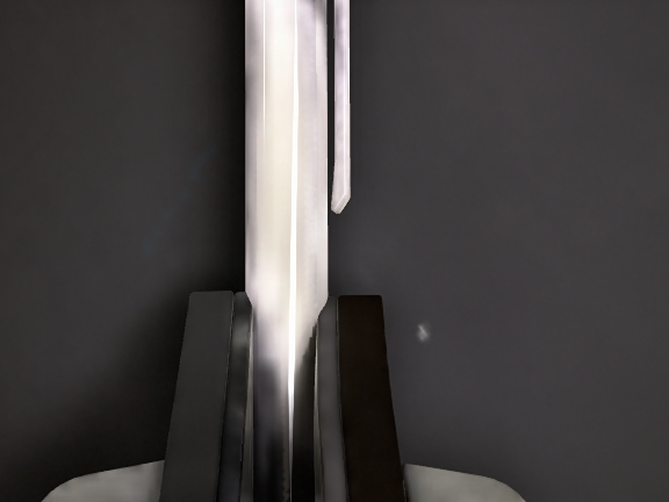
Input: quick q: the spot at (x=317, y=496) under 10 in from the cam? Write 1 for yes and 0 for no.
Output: 1
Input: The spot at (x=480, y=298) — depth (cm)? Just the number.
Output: 14.2
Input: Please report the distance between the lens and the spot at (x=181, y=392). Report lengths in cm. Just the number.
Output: 10.3
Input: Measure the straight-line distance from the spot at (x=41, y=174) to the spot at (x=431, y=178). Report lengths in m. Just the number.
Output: 0.051
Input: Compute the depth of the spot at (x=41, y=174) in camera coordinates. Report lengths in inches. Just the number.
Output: 5.5
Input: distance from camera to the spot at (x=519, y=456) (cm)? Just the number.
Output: 14.2
